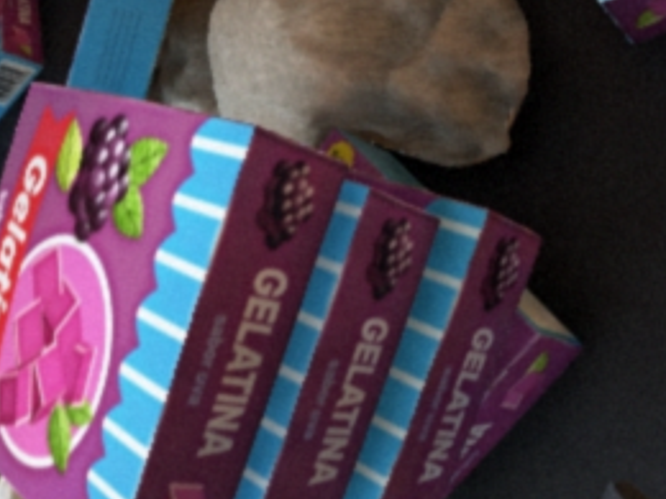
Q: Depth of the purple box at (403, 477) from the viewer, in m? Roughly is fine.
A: approximately 0.17 meters
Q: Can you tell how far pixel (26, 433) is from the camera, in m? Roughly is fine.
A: approximately 0.17 meters
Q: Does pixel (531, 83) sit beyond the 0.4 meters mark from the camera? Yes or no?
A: no
